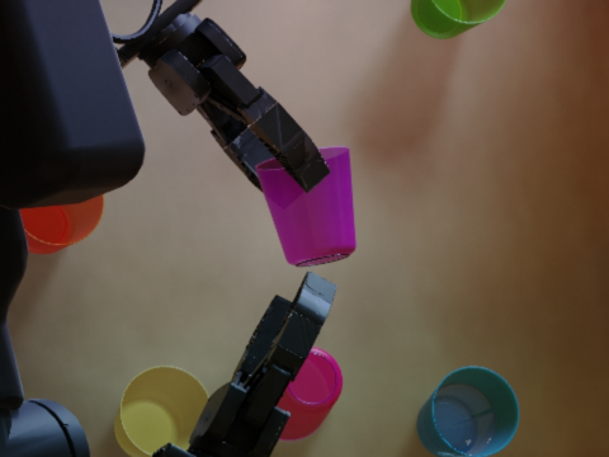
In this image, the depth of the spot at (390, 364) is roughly 2.36 m.
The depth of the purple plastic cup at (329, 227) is 2.12 m.
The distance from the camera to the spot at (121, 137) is 1.64 m.
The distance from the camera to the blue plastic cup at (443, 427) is 2.31 m.
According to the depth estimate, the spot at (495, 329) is 2.39 m from the camera.
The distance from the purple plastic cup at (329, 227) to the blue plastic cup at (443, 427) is 0.28 m.
